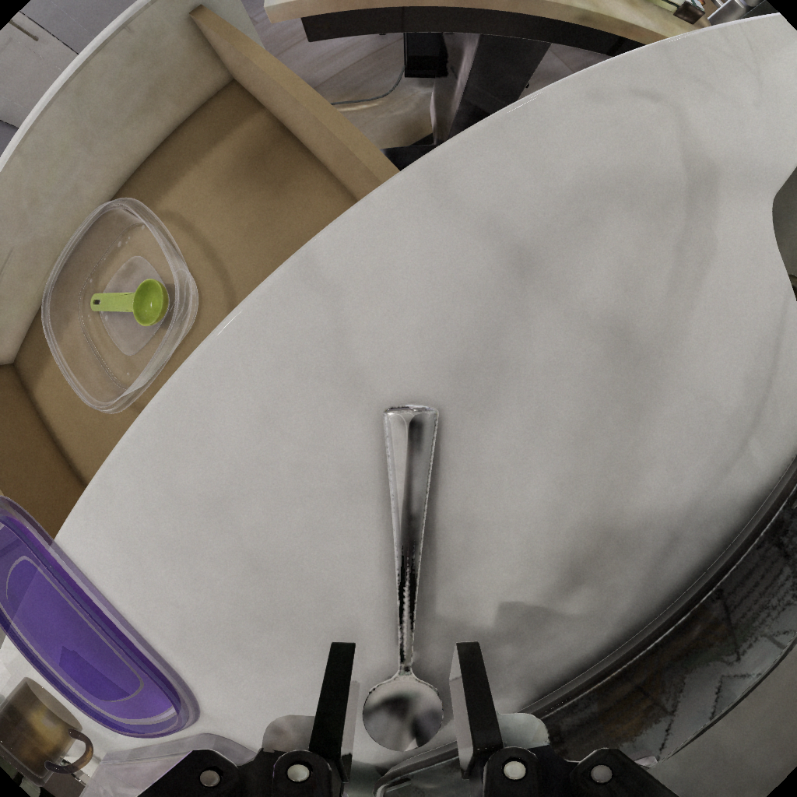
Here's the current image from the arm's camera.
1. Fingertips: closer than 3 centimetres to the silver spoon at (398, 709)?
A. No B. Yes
A
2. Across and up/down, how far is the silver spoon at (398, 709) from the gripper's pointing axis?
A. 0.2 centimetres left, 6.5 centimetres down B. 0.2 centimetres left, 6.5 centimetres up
A
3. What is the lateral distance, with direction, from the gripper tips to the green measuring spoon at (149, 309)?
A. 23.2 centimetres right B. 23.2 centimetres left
B
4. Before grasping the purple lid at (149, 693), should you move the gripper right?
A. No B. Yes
A
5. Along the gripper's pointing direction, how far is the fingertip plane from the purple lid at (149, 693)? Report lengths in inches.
0.7 inches.
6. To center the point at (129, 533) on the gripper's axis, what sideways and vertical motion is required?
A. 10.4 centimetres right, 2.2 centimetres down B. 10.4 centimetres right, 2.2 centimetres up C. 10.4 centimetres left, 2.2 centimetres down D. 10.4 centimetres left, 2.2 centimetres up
D
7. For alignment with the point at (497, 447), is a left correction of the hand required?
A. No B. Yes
A
